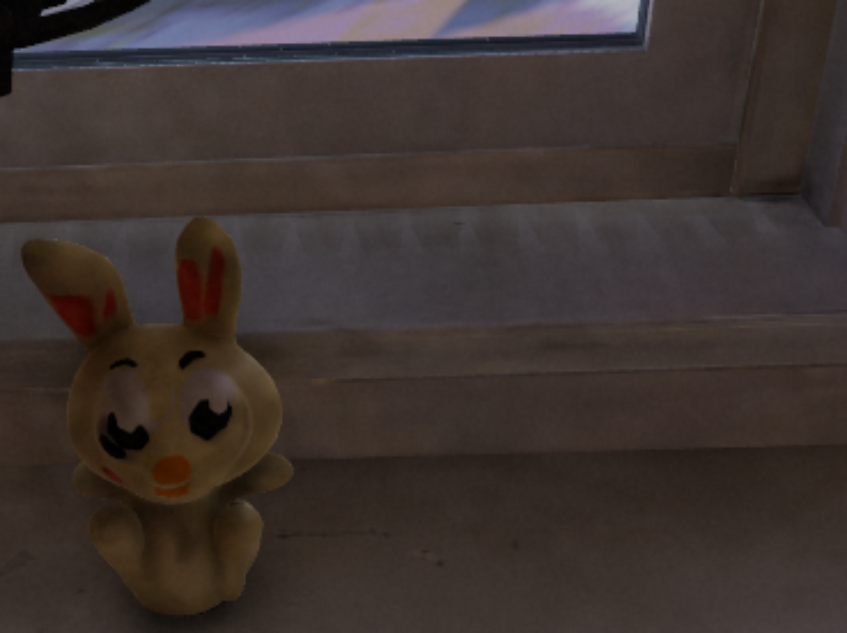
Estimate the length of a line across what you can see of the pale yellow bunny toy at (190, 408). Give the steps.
Physical size ≈ 6.2 cm
Edge pixels: (69, 437), (277, 389)
Size in the image = sqrt((277 - 69)^2 + (437 - 389)^2) = 213 px
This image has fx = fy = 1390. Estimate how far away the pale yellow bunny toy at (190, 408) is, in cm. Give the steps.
Distance from the camera = focal length * physical size / size in the image = 1390 * 6.2 / 213 = 40.5 cm
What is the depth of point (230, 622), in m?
0.432
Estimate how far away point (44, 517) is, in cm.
48.0
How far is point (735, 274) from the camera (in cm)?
45.1
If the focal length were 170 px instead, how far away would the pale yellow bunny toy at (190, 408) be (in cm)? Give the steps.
Distance from the camera = focal length * physical size / size in the image = 170 * 6.2 / 213 = 4.9 cm
